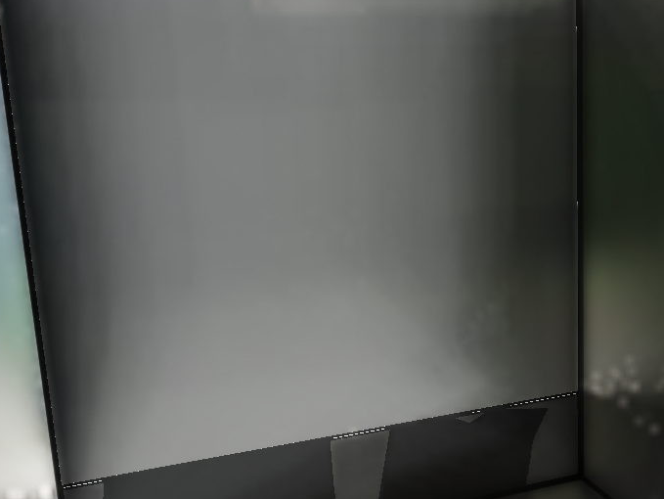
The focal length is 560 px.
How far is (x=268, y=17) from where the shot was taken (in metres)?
0.180

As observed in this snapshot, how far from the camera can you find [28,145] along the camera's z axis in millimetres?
167

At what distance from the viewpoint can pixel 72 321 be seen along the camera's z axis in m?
0.179

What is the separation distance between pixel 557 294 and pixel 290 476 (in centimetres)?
12.5

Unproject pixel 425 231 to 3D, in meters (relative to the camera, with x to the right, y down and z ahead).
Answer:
(0.034, -0.007, 0.207)

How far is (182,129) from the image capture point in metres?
0.178

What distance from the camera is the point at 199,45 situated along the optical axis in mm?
175

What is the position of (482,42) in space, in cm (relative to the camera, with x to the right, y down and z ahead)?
(5.4, -7.5, 20.1)

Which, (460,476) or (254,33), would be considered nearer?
(254,33)

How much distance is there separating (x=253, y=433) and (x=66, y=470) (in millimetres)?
63

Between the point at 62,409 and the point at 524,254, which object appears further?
the point at 524,254

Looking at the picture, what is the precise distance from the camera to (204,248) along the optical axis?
0.612 feet

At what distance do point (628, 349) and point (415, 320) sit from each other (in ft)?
0.252

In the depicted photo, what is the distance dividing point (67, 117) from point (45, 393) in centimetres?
8.9

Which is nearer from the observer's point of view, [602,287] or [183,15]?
[183,15]

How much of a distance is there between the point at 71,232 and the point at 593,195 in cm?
18.8

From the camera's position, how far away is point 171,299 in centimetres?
18.6

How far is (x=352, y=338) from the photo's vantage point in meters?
0.206

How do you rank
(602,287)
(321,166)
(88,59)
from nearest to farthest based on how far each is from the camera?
(88,59) < (321,166) < (602,287)

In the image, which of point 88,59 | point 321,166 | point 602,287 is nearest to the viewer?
point 88,59

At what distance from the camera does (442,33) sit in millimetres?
197

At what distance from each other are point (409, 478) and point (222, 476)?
7.2cm

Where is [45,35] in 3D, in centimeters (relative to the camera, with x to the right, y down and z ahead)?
(-8.7, -6.5, 16.3)
